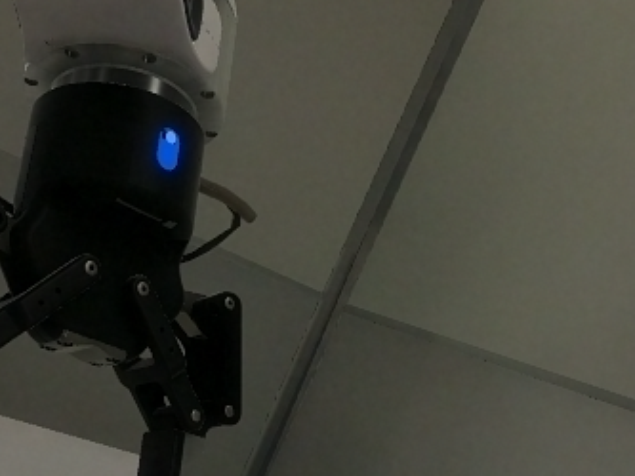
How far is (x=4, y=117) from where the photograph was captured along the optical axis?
1517mm

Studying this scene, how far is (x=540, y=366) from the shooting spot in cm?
147.8

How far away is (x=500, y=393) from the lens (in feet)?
4.946

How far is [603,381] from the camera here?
54.99 inches

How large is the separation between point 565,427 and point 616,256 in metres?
0.272

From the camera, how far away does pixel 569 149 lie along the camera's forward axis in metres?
1.604

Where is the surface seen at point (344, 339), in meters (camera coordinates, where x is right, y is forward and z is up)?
(0.050, 1.793, -0.199)

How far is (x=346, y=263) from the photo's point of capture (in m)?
1.815

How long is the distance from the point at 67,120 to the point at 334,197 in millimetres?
1448

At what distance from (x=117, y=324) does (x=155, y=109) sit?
0.282ft

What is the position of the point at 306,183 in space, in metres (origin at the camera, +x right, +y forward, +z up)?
(-0.025, 1.769, 0.099)

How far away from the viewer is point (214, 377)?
15.65 inches

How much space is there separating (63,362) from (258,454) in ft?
1.404

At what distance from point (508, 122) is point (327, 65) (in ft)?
1.126

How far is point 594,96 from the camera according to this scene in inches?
63.47

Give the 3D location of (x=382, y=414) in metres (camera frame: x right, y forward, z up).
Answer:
(0.115, 1.657, -0.317)

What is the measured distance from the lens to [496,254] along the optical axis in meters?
1.622

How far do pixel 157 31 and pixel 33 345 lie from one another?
4.307ft
